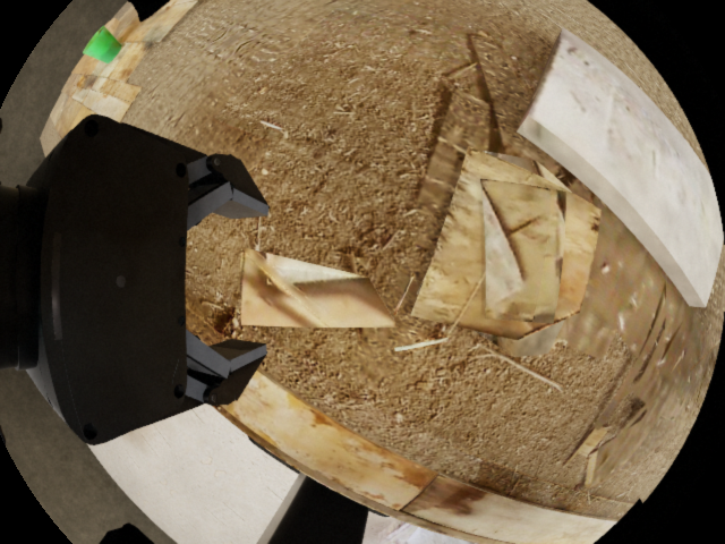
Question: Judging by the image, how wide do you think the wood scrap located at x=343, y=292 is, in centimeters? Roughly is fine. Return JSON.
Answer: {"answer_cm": 5}

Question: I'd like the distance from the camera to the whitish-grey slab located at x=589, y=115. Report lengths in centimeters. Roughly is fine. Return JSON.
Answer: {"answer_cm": 15}

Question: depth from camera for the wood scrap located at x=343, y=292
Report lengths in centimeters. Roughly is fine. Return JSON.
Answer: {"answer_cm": 21}

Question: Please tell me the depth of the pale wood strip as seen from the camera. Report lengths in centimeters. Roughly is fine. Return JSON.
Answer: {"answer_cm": 18}

